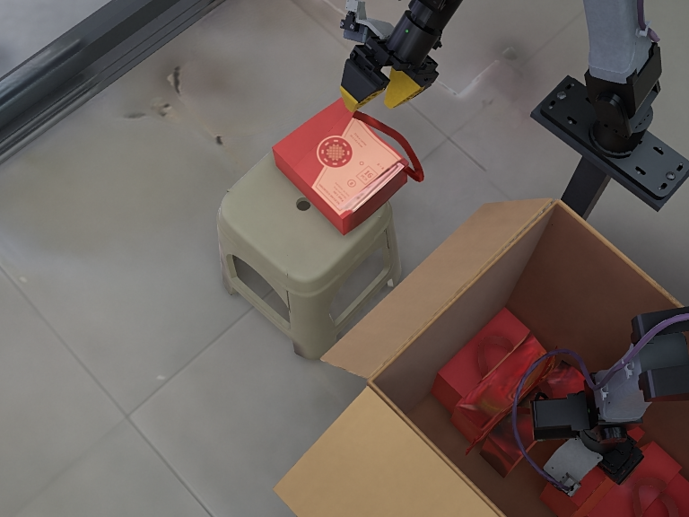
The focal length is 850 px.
> is the red gift box at <362, 161> closer than 0.77 m to the camera
No.
> How far is the low stool at <247, 210> to the spot at <388, 50> (meters)? Leave out the unit.
0.338
> Tell me the distance between the red gift box at <362, 161> and the spot at <410, 276>. Answer in meters. Leave out the unit.
0.212
> need distance the spot at <575, 369> to the spot at <595, 424>
Answer in meters. Leave out the unit.
0.284
